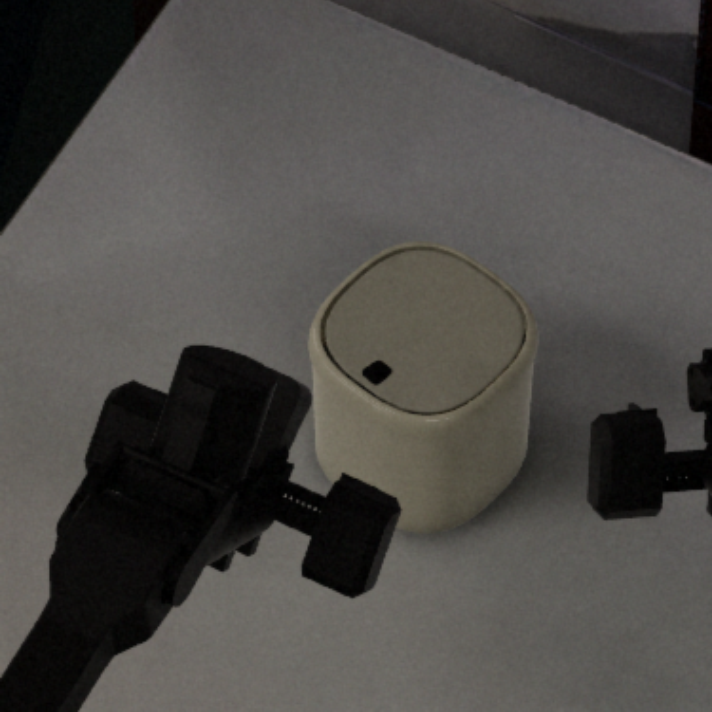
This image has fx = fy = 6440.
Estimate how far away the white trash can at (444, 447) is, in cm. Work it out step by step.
Physical size ≈ 13.7 cm
Edges: (315, 449), (527, 447)
Apparent size = √((527 - 315)² + (449 - 447)²) = 212 px
Depth = focal length × physical size / apparent size = 6440 × 13.7 / 212 = 416.2 cm
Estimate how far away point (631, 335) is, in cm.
426.3
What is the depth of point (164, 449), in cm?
365.7
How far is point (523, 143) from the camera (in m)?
4.35
